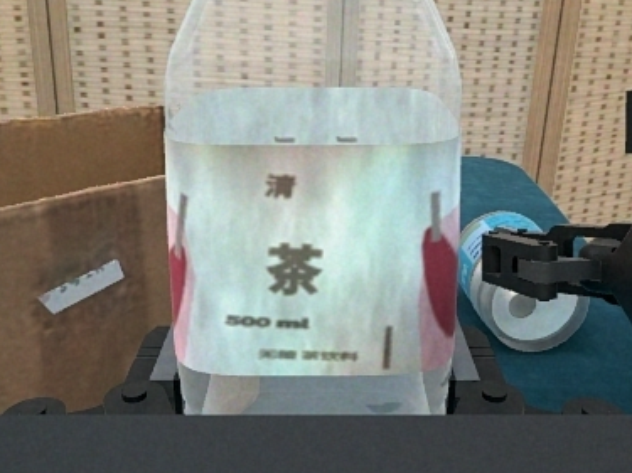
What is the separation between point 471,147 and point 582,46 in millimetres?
258

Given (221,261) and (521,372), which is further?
(521,372)

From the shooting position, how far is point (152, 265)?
0.36 meters

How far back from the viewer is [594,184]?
145.2 cm

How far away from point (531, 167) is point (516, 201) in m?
0.66

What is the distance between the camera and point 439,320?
150 mm

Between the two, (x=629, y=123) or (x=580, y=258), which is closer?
(x=629, y=123)

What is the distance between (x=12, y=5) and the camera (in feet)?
4.09

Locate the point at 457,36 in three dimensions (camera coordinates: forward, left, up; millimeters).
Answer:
(1278, -241, 341)

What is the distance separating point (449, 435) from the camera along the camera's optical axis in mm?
33

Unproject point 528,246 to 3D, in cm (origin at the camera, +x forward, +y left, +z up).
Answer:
(34.3, -9.6, -0.5)

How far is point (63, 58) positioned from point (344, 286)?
1.28m

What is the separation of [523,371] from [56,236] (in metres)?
0.30

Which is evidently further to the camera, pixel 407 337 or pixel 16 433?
pixel 407 337

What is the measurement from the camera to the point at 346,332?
14.8 centimetres

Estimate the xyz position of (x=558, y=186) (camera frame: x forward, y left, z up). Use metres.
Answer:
(1.413, -0.453, 0.094)

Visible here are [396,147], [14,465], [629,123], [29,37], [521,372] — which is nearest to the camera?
[14,465]

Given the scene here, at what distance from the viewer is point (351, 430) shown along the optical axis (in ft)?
0.11

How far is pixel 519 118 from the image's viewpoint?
135.8 centimetres

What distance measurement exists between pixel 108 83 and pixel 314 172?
4.149 feet

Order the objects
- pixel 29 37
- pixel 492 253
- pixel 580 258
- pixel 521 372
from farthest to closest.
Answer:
pixel 29 37
pixel 521 372
pixel 492 253
pixel 580 258

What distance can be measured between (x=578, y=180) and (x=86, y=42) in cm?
93.0

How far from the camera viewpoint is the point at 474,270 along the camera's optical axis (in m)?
0.51
